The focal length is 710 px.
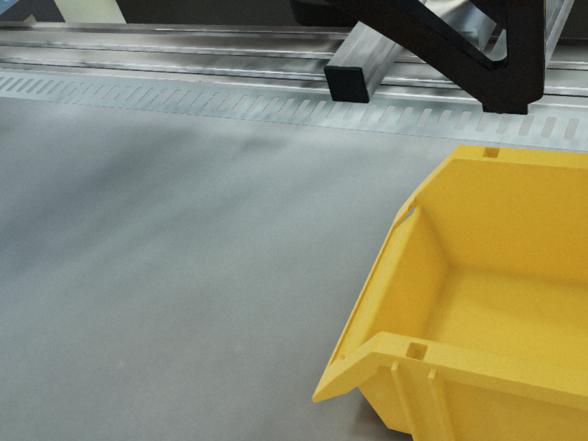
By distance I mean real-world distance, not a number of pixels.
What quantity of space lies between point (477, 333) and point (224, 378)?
0.434 ft

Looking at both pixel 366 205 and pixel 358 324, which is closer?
pixel 358 324

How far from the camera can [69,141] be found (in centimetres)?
59.5

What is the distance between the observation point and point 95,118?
0.610m

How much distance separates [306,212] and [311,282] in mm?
60

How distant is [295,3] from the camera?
1287 mm

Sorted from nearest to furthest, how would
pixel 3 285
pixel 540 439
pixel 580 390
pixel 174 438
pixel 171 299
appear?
pixel 580 390 < pixel 540 439 < pixel 174 438 < pixel 171 299 < pixel 3 285

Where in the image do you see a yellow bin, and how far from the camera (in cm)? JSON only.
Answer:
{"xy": [575, 345], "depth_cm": 32.9}

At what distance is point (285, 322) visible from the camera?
39.3 centimetres

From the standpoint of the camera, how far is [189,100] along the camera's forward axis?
1.932 feet

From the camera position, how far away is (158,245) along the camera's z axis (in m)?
0.469

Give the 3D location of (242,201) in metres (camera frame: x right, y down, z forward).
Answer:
(-0.034, -0.013, 0.478)

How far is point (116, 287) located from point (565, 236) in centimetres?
26.8

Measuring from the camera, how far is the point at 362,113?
0.511m

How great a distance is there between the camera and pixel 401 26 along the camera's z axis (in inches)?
7.49

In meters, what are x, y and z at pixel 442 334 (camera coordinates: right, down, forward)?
(0.074, 0.057, 0.355)

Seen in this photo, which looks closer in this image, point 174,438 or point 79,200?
point 174,438

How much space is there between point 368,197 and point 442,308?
0.105 metres
